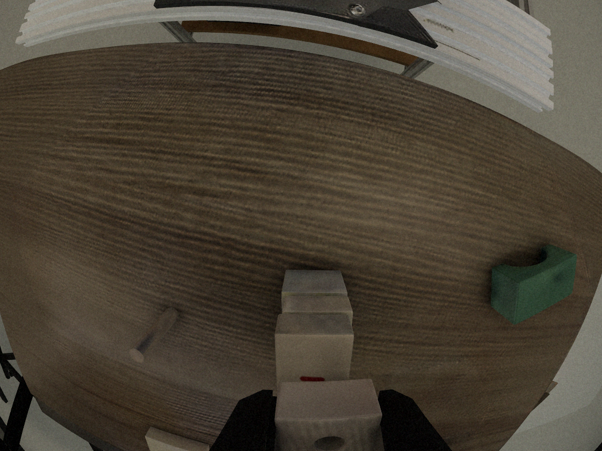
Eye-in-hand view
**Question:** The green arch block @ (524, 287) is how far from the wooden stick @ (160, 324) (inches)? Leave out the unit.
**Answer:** 8.3

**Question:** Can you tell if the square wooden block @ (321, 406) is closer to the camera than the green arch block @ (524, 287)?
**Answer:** Yes

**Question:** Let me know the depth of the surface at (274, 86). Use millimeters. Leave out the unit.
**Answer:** 132

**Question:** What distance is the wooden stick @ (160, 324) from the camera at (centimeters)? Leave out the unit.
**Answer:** 13.8

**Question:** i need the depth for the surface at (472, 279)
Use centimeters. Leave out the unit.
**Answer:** 15.2

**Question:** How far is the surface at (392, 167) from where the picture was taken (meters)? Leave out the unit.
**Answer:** 0.139

